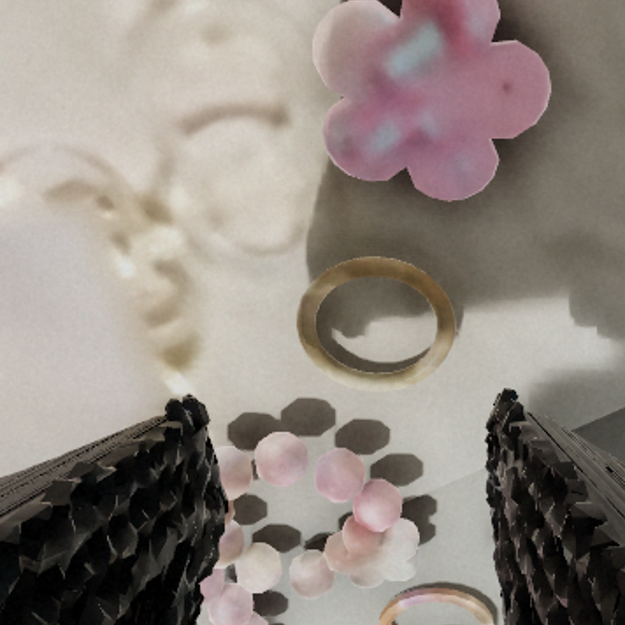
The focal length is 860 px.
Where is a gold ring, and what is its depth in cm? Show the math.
Position in the image: (334, 272)
Edges: (297, 323), (456, 323)
Size in the image = 456 - 297 = 159 px
Actual size: about 2.3 cm
Distance from the camera = focal length * actual size / size in the image = 860 * 2.3 / 159 = 12.4 cm
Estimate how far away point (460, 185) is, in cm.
10.5
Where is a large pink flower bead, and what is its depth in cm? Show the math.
Position in the image: (402, 69)
Edges: (321, 132), (532, 50)
Size in the image = sqrt((532 - 321)^2 + (132 - 50)^2) = 226 px
Actual size: about 2.7 cm
Distance from the camera = focal length * actual size / size in the image = 860 * 2.7 / 226 = 10.3 cm
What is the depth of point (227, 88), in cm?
10.7
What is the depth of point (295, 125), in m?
0.109
